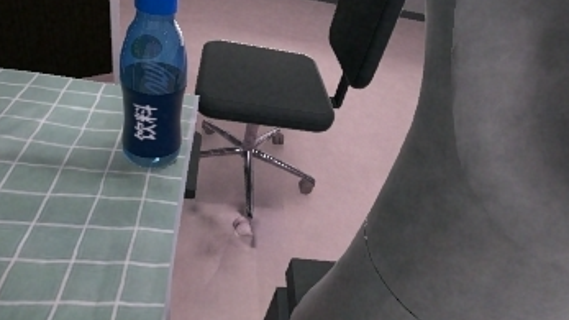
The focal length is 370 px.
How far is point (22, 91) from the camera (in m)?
0.518
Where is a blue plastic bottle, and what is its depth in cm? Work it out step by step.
Location: (141, 86)
Endpoints: (121, 88), (185, 88)
Apparent size = 185 − 121 = 64 px
Physical size ≈ 6.6 cm
Distance from the camera = focal length × physical size / apparent size = 370 × 6.6 / 64 = 38.2 cm
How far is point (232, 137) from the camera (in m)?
1.547
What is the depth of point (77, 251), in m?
0.347
